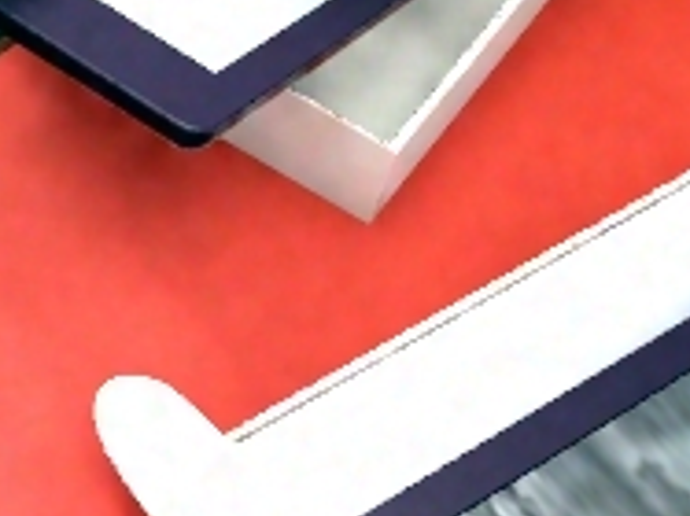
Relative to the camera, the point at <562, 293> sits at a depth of seventeen inches.
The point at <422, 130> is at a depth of nineteen inches.
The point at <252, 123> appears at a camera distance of nineteen inches.
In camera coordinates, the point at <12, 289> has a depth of eighteen inches.
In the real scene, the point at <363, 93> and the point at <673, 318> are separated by five inches, point to point.
